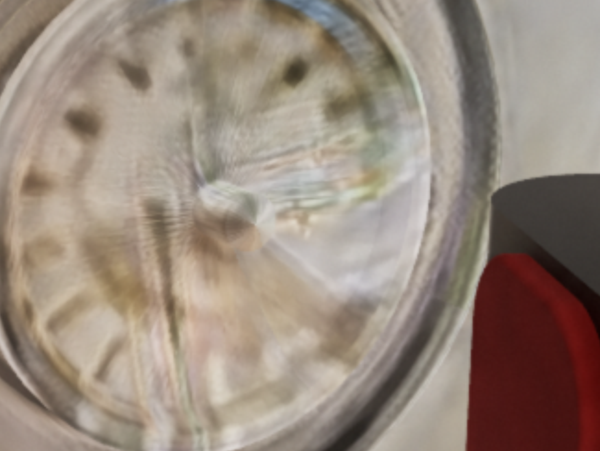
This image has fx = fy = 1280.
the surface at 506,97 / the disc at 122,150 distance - 0.08m
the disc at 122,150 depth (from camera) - 0.18m
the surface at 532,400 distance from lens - 0.11m
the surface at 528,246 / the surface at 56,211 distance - 0.08m
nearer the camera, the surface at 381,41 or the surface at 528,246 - the surface at 528,246
